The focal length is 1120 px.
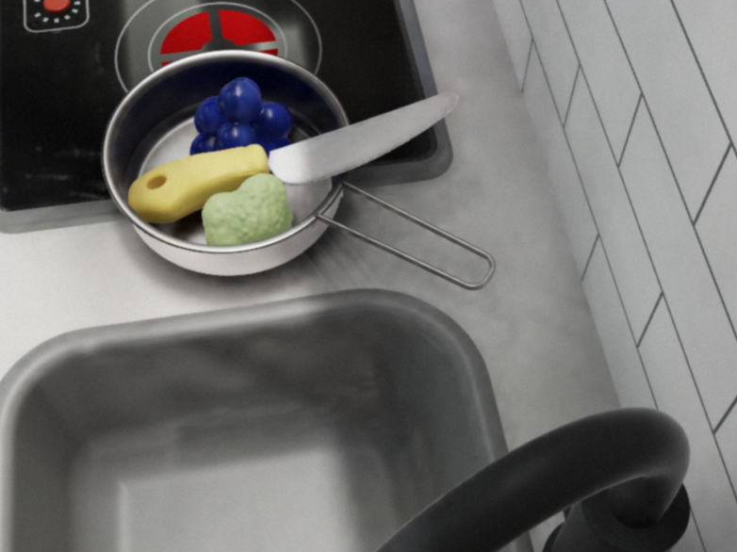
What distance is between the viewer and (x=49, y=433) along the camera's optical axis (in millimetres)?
428

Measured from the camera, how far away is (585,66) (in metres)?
0.401

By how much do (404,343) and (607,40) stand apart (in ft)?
0.456

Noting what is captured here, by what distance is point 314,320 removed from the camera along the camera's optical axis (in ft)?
1.396

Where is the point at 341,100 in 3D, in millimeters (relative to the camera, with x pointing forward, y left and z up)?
(484, 12, 76)

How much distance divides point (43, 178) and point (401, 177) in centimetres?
14.7

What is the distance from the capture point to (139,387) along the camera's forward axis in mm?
438

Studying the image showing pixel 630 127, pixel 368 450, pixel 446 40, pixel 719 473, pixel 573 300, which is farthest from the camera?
pixel 446 40

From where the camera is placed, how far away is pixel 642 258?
369mm

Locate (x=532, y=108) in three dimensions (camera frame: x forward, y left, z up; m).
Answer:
(0.480, -0.071, 0.072)

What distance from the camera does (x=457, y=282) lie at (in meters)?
0.401

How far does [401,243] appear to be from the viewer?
0.450 meters

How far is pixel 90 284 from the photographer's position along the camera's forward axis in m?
0.438

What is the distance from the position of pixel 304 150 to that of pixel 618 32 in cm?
13.1

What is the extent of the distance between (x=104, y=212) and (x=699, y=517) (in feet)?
0.838

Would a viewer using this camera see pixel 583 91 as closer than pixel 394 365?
Yes

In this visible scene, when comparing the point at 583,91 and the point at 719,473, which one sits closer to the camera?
the point at 719,473

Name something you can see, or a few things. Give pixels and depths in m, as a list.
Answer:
- toy knife (361, 145): 0.426 m
